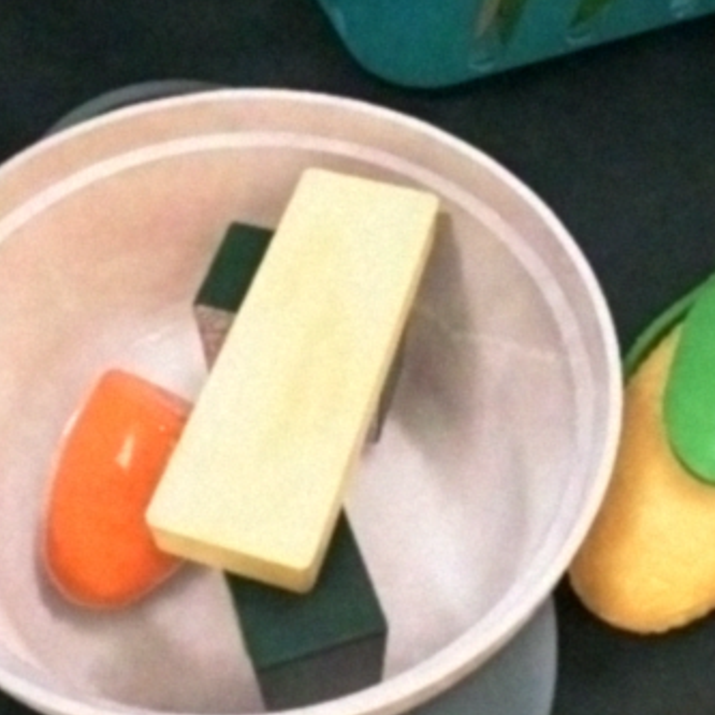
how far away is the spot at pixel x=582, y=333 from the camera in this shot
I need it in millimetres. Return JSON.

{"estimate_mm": 150}

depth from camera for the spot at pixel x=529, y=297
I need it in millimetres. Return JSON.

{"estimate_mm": 161}

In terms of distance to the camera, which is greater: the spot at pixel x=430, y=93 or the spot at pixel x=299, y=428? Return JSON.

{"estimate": "spot at pixel x=430, y=93"}

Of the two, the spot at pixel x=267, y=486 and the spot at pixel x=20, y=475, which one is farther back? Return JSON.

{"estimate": "spot at pixel x=20, y=475"}

